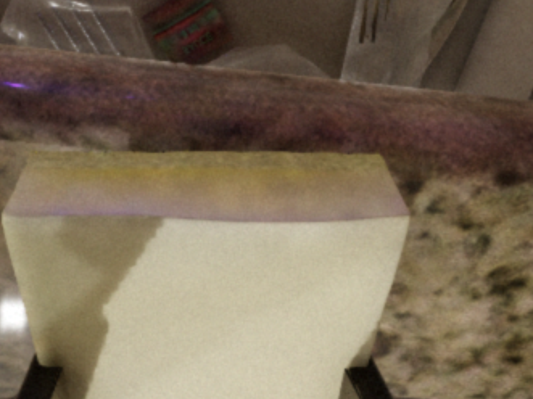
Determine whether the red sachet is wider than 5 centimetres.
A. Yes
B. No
B
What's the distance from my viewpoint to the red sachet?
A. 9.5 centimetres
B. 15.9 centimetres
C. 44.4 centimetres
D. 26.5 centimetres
D
